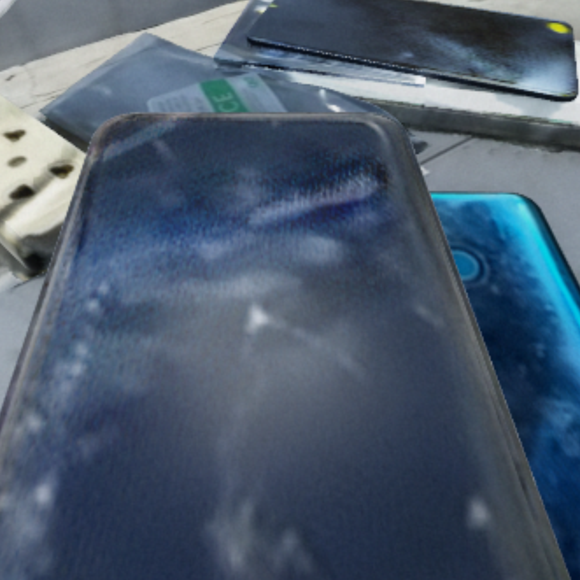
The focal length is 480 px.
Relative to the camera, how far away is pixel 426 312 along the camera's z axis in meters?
0.098

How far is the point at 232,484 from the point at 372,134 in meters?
0.093

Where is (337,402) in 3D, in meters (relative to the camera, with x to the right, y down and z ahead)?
(0.007, 0.018, 0.086)

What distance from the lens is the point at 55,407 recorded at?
8.1 cm

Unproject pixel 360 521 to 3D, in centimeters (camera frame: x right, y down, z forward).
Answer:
(0.9, 3.2, 7.7)

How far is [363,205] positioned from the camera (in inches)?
4.42

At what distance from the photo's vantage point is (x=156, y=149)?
11.8 cm

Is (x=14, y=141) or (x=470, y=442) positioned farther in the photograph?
(x=14, y=141)

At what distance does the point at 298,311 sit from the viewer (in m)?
0.095

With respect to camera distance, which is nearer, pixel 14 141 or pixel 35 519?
pixel 35 519

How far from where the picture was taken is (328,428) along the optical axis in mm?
84

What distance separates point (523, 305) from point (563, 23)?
0.171 metres

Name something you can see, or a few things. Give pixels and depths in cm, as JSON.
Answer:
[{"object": "white box tray", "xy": [528, 106], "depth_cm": 21.0}, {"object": "black smartphone", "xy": [344, 32], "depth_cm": 22.5}]

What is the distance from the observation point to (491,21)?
23.5 centimetres

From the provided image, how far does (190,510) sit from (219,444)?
10 millimetres

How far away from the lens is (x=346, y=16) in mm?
235

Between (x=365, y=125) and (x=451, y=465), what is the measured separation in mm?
87
